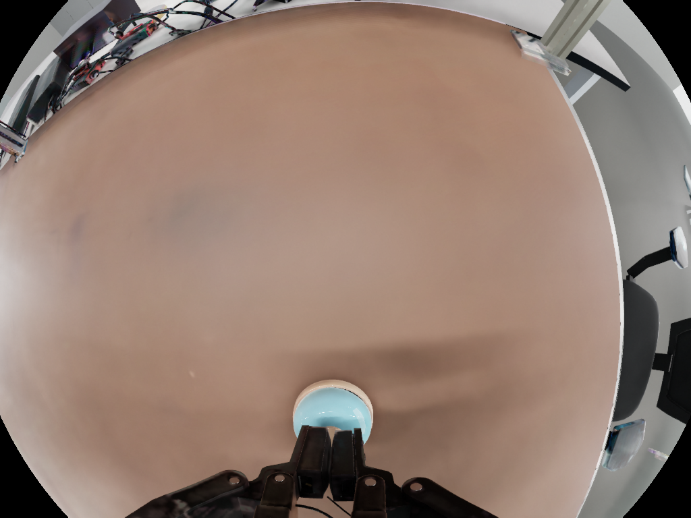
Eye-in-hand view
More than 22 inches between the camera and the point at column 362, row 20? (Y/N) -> N
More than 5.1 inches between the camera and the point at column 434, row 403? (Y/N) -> Y
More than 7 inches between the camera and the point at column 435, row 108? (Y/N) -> Y
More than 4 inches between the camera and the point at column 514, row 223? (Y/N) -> Y
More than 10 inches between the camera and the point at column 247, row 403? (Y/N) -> N
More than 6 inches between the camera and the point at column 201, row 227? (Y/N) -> Y
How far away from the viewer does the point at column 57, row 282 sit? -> About 8.0 inches
